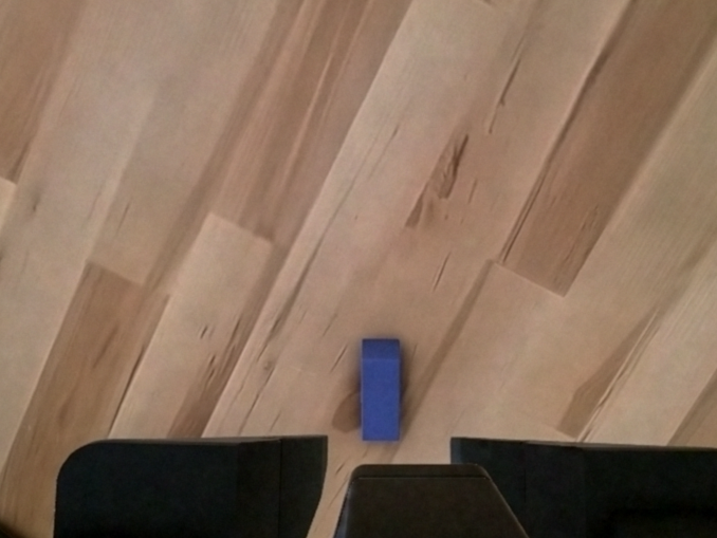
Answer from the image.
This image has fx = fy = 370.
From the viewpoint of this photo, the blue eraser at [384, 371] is 18.1 cm away.
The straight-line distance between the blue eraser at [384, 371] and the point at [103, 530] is 13.3 cm.
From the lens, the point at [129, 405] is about 19.7 cm away.
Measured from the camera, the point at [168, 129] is 18.0 cm away.
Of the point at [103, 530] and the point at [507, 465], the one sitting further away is the point at [507, 465].
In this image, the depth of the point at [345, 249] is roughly 18.3 cm.
